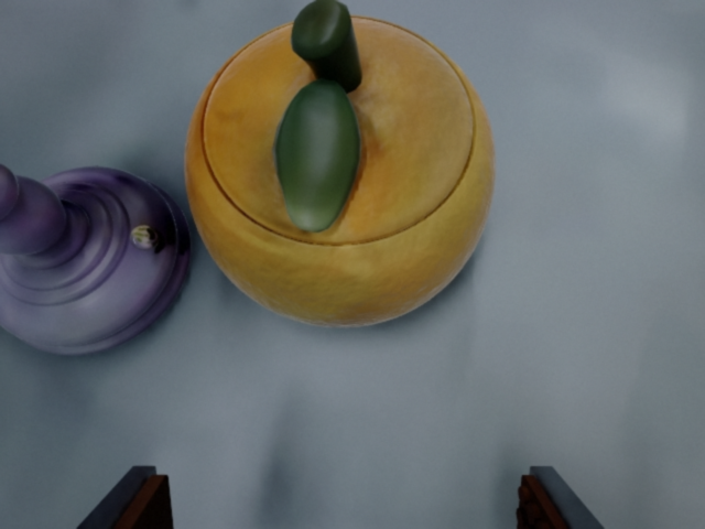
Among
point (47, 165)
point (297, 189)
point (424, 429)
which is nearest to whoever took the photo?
point (297, 189)

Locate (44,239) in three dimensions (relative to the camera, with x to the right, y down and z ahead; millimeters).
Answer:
(-93, -8, 119)

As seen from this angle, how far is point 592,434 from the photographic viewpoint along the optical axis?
0.137m

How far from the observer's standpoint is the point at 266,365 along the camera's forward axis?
145 millimetres

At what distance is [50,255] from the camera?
0.416 feet

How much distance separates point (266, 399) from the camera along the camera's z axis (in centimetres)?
14.1

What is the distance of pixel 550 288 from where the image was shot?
6.06 inches

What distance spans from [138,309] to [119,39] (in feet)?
0.478

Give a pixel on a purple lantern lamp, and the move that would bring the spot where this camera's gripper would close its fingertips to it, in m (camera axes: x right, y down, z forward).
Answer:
(123, 261), offset (-0.078, -0.050, 0.049)

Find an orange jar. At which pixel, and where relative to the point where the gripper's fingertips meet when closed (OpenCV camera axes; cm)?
(408, 279), offset (1.7, -4.5, 1.5)

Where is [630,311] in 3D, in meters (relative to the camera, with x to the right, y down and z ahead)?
(0.107, 0.018, 0.151)

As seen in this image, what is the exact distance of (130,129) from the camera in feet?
0.584

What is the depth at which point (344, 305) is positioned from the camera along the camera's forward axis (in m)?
0.106

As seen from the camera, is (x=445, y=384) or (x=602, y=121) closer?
(x=445, y=384)

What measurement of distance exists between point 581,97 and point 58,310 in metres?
0.232

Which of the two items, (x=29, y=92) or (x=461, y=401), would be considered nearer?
(x=461, y=401)

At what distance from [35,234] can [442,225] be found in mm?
117

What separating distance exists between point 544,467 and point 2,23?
0.296 metres

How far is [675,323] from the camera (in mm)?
149
